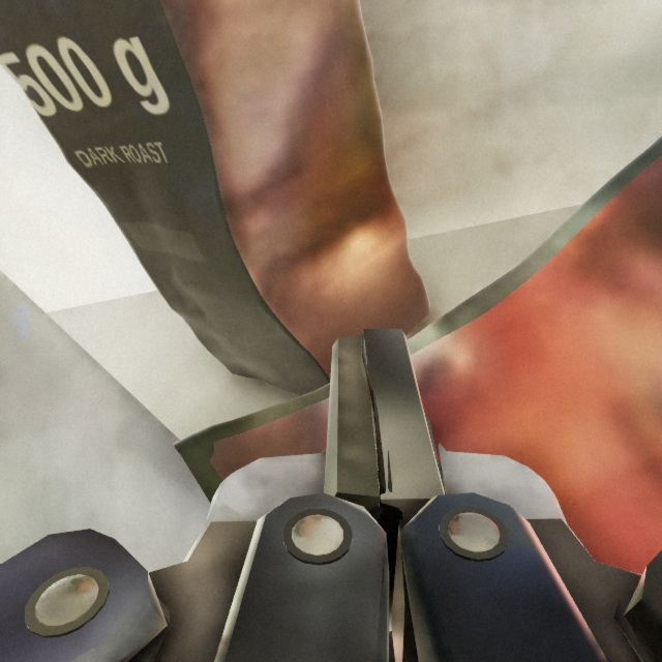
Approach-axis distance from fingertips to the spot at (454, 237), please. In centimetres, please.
It's 13.7 centimetres.
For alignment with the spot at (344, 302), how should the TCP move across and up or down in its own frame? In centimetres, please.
It's 0.1 centimetres left and 1.9 centimetres down.
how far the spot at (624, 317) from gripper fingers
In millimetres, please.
approx 53 millimetres
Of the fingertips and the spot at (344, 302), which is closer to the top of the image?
The spot at (344, 302) is nearer the top of the image than the fingertips.
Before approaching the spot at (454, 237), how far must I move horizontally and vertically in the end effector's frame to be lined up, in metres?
It's 0.044 metres right and 0.018 metres down in the gripper's frame.
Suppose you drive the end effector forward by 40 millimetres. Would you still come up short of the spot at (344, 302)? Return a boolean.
true
